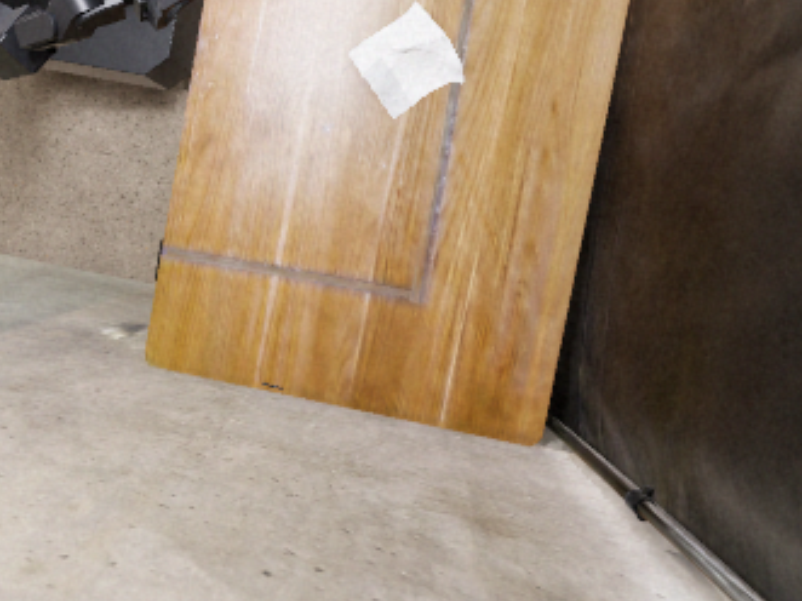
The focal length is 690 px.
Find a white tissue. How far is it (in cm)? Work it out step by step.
Position in the image: (388, 61)
Edge pixels: (373, 87), (446, 36)
Apparent span = sqrt((446 - 373)^2 + (87 - 36)^2) = 89 px
True span: about 15.2 cm
Distance = focal length * true span / apparent span = 690 * 15.2 / 89 = 117.8 cm
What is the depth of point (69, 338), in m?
1.397
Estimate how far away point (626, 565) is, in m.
0.832
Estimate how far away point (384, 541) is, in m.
0.785
